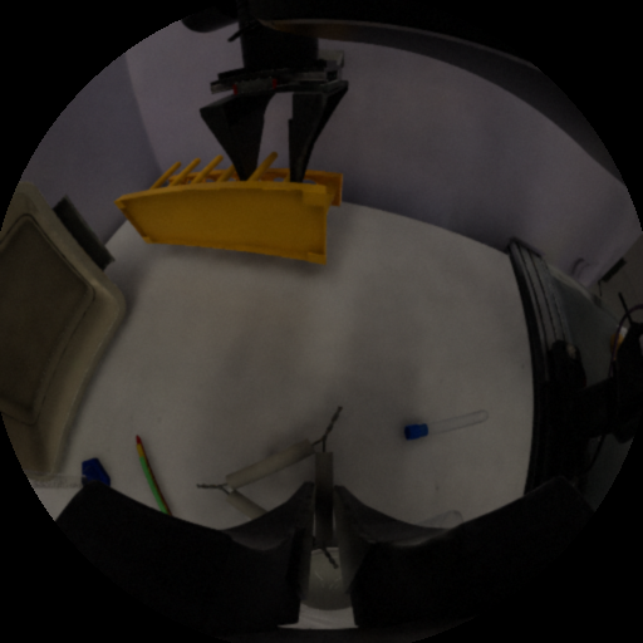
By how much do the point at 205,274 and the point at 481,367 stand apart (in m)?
0.32

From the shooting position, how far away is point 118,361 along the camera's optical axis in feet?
0.61

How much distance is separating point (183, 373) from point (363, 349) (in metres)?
0.17

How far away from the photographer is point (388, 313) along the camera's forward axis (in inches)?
8.60

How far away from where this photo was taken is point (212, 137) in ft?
0.94

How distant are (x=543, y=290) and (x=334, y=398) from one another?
38.4 centimetres

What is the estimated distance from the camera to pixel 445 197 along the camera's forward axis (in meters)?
0.30

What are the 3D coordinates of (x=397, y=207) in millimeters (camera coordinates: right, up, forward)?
(132, 197, 350)

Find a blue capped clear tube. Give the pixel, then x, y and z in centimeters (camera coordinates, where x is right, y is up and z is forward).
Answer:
(430, 428), at (8.6, -8.5, 15.4)

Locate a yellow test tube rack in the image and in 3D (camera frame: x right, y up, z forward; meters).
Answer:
(274, 212), at (-0.036, 0.084, 0.162)

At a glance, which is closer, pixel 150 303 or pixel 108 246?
pixel 150 303

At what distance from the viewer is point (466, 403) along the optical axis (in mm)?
174

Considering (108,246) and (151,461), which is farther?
(108,246)

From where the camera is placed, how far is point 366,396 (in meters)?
0.18

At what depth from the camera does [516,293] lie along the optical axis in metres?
0.24

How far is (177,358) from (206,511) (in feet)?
0.47

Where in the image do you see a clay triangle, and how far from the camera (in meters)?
(300,452), 0.110 meters

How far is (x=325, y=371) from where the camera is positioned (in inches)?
7.51

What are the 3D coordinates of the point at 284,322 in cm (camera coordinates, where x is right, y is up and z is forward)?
(-3.4, -0.1, 21.2)

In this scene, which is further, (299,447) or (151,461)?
(151,461)
